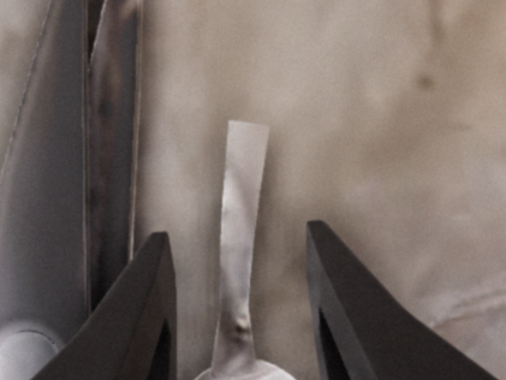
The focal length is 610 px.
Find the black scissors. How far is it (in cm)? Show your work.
Location: (71, 248)
Edges: (9, 144), (137, 164)
Span in the image = sqrt((137 - 9)**2 + (164 - 144)**2) = 130 px
Real span ~ 2.4 cm
Distance = focal length * real span / span in the image = 610 * 2.4 / 130 = 11.3 cm
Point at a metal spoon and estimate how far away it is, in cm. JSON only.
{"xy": [254, 378], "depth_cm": 12.0}
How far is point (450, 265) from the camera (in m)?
0.124
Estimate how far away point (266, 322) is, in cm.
12.6
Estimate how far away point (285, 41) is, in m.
0.118
